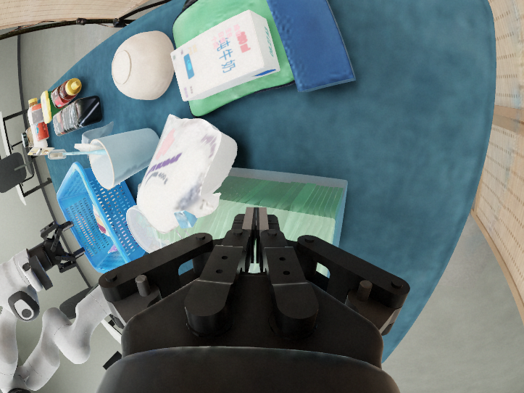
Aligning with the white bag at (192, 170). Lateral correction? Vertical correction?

left 6.8 cm, up 1.9 cm

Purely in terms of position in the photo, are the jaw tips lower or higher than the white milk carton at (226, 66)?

lower

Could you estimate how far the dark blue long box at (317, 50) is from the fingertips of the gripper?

16.3 cm

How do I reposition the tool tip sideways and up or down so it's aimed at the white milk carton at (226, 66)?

left 3.1 cm, up 12.5 cm

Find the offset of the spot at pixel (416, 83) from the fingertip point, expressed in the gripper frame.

right 15.9 cm, up 11.9 cm, forward 6.6 cm

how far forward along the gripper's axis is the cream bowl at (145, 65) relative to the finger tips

15.9 cm

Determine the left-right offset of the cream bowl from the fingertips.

left 15.2 cm

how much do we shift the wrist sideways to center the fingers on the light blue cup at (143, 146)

left 17.9 cm

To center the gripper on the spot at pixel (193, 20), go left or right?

left

